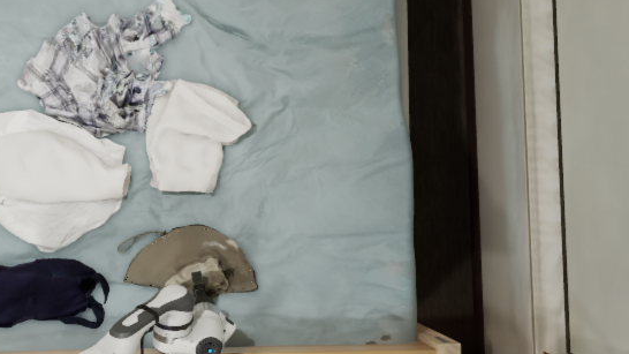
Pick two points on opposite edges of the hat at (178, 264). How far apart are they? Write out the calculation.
Physical size ≈ 33.8 cm
Edge pixels: (126, 272), (245, 254)
Size in pixels = sqrt((245 - 126)^2 + (272 - 254)^2) = 120 px
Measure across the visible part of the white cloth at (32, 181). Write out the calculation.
Physical size ≈ 33.8 cm
Edge pixels: (12, 232), (58, 121)
Size in pixels = sqrt((58 - 12)^2 + (232 - 121)^2) = 120 px
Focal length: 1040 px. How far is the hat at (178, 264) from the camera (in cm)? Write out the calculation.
Depth = focal length * physical size / size in pixels = 1040 * 33.8 / 120 = 292.9 cm
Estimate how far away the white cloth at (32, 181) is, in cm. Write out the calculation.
Depth = focal length * physical size / size in pixels = 1040 * 33.8 / 120 = 292.9 cm
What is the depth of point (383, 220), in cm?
300.1
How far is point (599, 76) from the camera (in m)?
2.754
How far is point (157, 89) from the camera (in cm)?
296.4
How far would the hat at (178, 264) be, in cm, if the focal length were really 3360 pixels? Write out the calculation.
Depth = focal length * physical size / size in pixels = 3360 * 33.8 / 120 = 946.4 cm
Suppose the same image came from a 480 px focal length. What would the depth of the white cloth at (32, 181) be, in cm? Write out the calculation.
Depth = focal length * physical size / size in pixels = 480 * 33.8 / 120 = 135.2 cm
